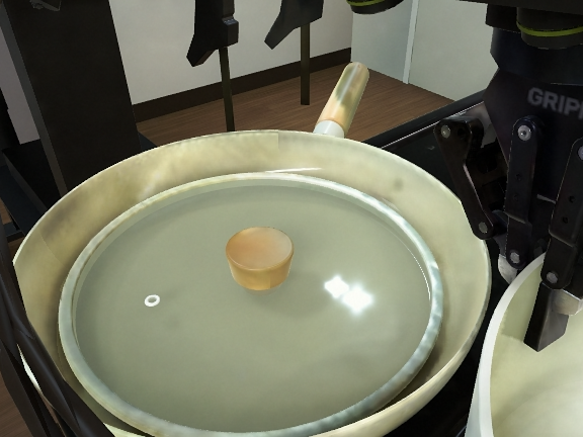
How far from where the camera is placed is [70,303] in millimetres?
309

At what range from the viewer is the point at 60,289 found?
33.0 cm

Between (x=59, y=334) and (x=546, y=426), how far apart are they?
28.0 cm

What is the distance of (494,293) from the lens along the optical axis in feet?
1.167

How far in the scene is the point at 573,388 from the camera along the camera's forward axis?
0.260 m

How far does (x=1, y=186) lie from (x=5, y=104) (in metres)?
0.247

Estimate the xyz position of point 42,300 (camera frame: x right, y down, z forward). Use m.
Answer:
(-0.152, 0.050, 0.312)

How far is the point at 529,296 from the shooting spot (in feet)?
0.659

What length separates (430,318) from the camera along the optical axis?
11.76 inches

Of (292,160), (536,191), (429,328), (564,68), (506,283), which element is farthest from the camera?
(292,160)

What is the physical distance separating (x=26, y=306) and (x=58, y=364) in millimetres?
40

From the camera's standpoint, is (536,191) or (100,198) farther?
(100,198)

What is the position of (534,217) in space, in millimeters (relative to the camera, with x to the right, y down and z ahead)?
(99, 0, 193)

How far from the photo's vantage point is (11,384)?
0.360 feet

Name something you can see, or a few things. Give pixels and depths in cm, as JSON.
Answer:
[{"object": "pot lid", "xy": [195, 276], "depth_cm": 32.9}]

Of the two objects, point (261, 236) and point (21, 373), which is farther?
point (261, 236)

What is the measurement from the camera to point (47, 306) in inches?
12.35

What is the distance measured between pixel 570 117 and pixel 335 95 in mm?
321
